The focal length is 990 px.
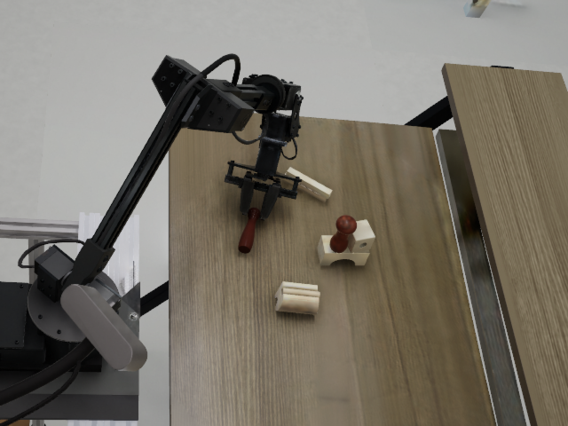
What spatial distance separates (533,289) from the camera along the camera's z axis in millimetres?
1194

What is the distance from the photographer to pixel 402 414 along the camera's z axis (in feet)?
3.963

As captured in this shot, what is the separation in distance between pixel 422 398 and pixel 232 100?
458mm

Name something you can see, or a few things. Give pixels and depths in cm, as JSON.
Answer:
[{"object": "light wooden stick", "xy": [327, 191], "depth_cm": 137.7}, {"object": "grooved light wooden block", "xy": [290, 306], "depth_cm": 124.6}, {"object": "dark red wooden pin", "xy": [336, 244], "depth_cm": 129.1}]

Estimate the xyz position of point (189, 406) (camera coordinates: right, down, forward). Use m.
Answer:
(-0.111, 0.227, 1.161)

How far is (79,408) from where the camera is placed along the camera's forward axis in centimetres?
113.5

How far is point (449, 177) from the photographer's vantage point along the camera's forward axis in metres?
1.467

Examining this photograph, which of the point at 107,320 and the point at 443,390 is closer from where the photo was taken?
the point at 107,320

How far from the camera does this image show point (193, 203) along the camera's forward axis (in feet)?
4.412

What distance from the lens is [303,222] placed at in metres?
1.362

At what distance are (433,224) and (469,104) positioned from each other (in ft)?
0.581

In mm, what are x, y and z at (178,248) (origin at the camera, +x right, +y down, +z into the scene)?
(-138, 47, 1295)

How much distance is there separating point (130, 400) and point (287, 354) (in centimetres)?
20.4

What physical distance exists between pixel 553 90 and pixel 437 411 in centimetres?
50.9

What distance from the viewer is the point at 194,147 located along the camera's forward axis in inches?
55.38

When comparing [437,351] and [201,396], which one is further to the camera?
[437,351]

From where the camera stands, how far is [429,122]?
151.8cm
